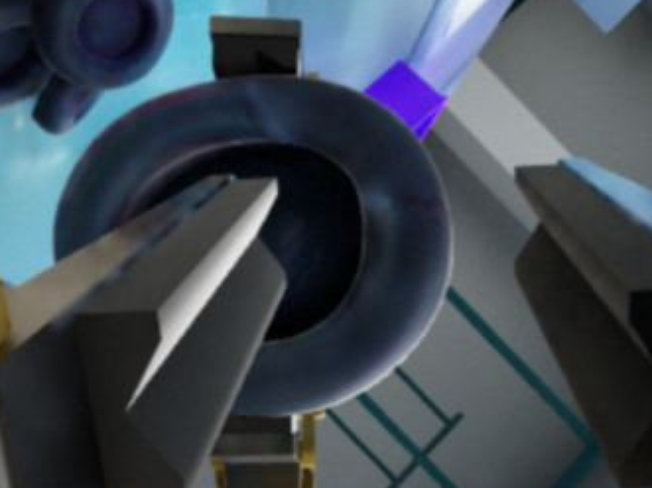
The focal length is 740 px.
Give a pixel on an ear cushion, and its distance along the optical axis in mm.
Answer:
(101, 48), 456 mm

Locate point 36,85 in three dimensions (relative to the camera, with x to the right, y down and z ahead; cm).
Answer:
(-17.4, -9.5, 46.8)

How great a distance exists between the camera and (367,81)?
1298mm

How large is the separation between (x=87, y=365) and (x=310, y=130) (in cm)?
11.2

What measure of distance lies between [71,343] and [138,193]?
122 millimetres

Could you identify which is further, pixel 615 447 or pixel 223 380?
pixel 223 380

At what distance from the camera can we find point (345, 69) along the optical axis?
3.677 ft

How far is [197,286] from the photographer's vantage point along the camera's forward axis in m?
0.080

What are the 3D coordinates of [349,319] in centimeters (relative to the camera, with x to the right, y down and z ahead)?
(0.5, 1.6, 16.0)

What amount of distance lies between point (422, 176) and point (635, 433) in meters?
0.102

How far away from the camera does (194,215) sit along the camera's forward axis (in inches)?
4.14

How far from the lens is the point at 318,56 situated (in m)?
0.960

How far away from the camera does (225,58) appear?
179 millimetres

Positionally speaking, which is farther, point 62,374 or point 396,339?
point 396,339

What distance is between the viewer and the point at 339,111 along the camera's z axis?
171 millimetres

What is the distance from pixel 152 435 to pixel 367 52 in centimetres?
111.0

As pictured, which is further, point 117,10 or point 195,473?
point 117,10

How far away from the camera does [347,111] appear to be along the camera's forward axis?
170 millimetres
